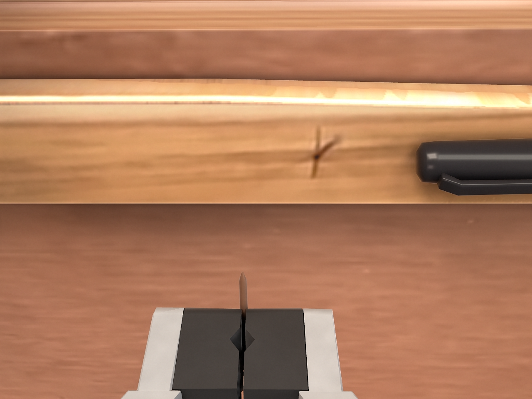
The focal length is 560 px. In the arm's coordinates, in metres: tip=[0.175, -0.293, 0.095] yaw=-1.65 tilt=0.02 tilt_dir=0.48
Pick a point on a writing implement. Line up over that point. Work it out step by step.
Writing implement: at (476, 161)
Where the gripper would land: (252, 182)
Gap right in the picture ≈ 0.049 m
Gap up in the picture ≈ 0.013 m
Picture right, in the arm's axes = (cos(yaw), sin(yaw)) = (cos(-1.65), sin(-1.65)) = (-0.079, -0.997)
Picture up, in the arm's axes = (-sin(yaw), cos(yaw)) = (0.997, -0.079)
Move = gap right · picture right + gap up · picture up = 0.049 · (-0.079, -0.997) + 0.013 · (0.997, -0.079) = (0.009, -0.050) m
Goal = tip + move = (0.175, -0.293) + (0.009, -0.050) = (0.184, -0.343) m
Distance to move = √(0.009² + (-0.050)²) = 0.051 m
Already lined up (within 0.02 m)? 0.051 ≥ 0.02, so no
